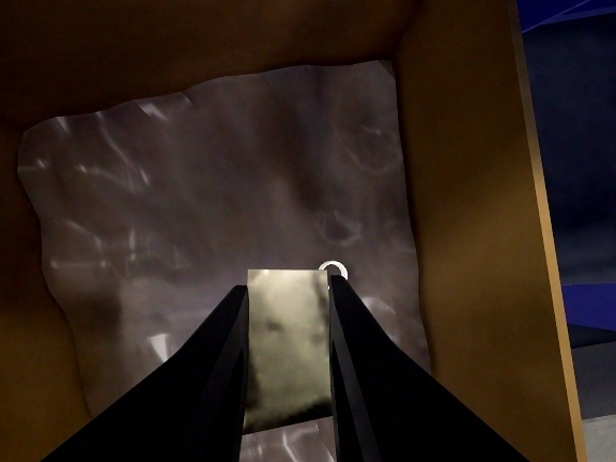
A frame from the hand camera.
1. Is pixel [481, 187] at a shallower depth than pixel [343, 338]?
no
2. How far back from the lens is pixel [117, 212]? Measure in cm. Digits only.
37
3. Tell me whether pixel [50, 334] is closer to the camera than pixel [153, 416].
no
4. Work out how far pixel [158, 424] is from the camera's viewpoint. Measure in cm. Digits only.
6
5. Depth estimate for pixel [28, 279], please. Measure in cm. Digits only.
35
